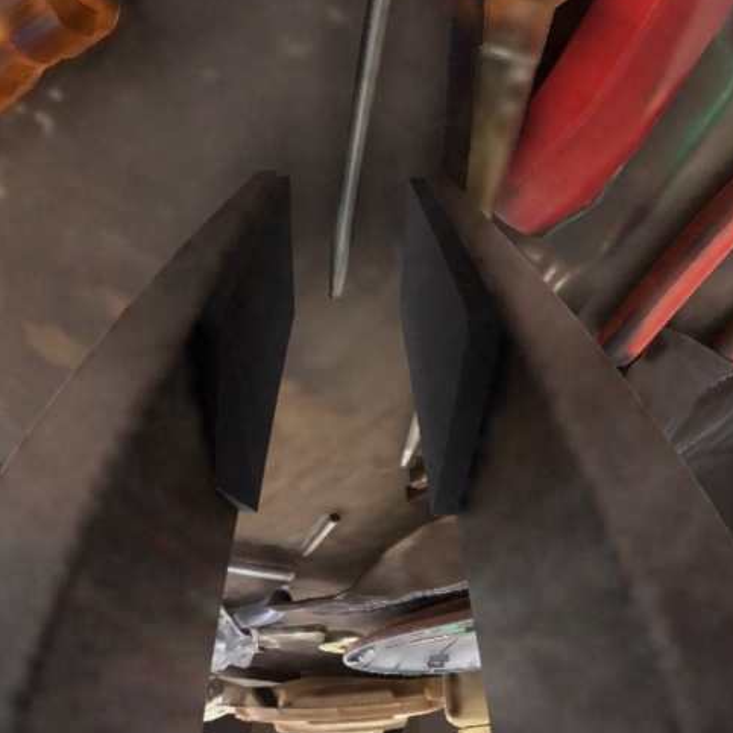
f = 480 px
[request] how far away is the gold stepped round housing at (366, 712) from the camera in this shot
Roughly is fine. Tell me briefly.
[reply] Roughly 33 cm.
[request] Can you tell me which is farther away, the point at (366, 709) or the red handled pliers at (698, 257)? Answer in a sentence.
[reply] The point at (366, 709), it's more distant.
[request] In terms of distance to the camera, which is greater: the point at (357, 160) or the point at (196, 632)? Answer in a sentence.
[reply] It's the point at (357, 160).
